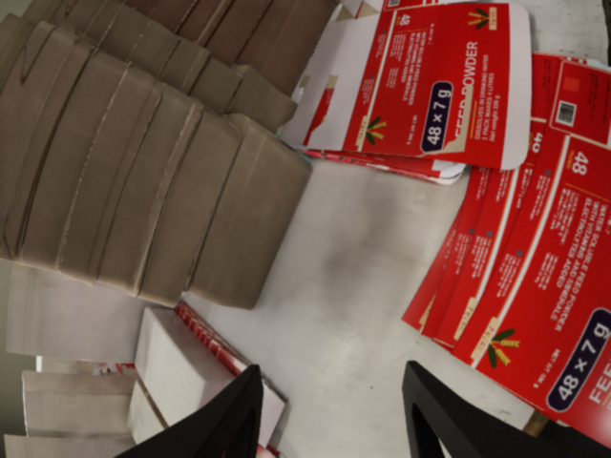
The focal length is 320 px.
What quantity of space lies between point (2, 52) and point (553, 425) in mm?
1183

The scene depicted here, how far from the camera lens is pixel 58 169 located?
0.737 ft

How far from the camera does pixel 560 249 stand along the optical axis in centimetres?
19.8

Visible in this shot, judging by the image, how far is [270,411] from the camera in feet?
1.13

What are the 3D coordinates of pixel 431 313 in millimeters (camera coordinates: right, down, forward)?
(114, 76, 265)

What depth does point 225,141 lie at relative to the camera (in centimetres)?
33.1

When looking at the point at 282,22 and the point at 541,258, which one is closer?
the point at 541,258

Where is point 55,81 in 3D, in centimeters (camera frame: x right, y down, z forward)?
(-22.5, -13.3, 20.2)

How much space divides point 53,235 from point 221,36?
34.1cm

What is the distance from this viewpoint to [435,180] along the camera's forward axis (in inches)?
11.59

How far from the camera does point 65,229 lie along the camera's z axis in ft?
0.79

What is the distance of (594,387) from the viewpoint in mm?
150

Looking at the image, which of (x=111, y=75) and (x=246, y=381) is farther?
(x=111, y=75)

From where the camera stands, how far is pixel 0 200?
7.36 inches

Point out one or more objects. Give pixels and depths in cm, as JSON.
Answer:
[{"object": "flattened red box", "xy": [514, 184], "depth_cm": 23.8}]

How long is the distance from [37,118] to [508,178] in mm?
425

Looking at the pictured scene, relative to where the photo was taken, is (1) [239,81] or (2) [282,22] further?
(2) [282,22]

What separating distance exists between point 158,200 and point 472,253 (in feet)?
0.99
